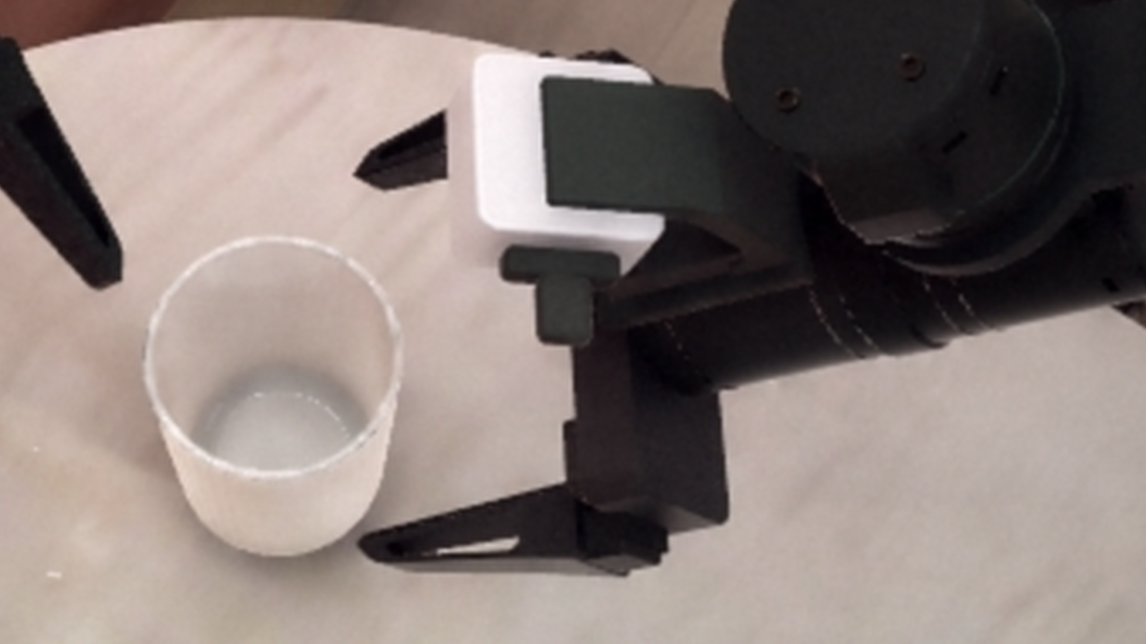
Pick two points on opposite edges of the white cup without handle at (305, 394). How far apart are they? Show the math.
Real size ≈ 6.9 cm
Edges: (149, 394), (396, 394)
Size in pixels = 396 - 149 = 247 px
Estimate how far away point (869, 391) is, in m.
0.805
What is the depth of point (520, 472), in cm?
78.9
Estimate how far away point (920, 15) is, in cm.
48.6
